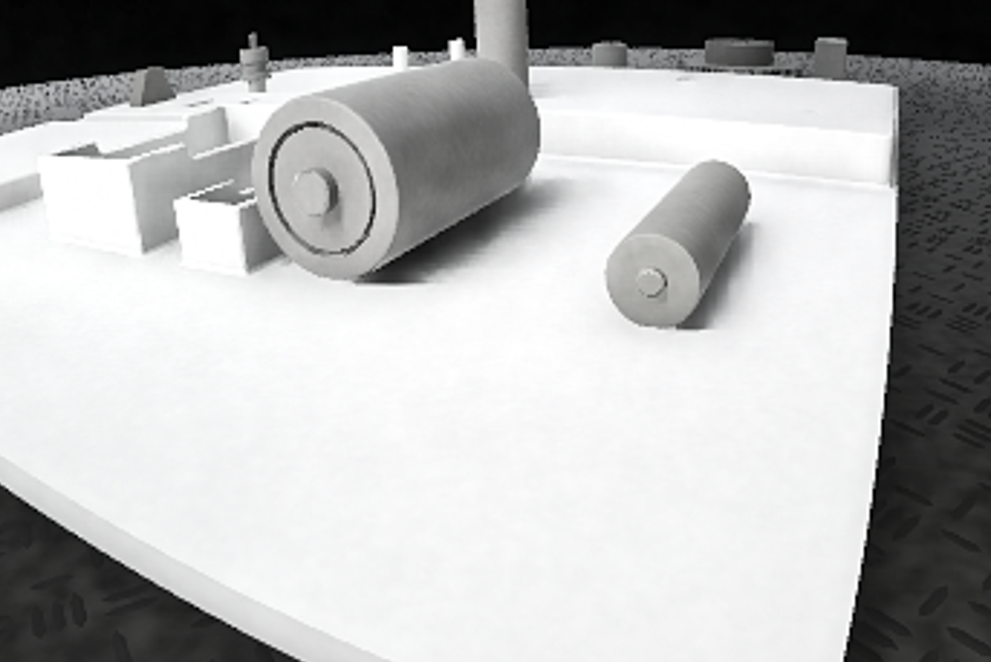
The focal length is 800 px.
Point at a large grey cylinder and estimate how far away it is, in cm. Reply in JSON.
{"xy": [342, 163], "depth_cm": 13.0}
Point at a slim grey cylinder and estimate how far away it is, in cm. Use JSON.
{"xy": [683, 244], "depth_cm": 11.0}
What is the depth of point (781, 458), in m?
0.082
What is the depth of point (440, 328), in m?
0.119
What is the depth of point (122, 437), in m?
0.090
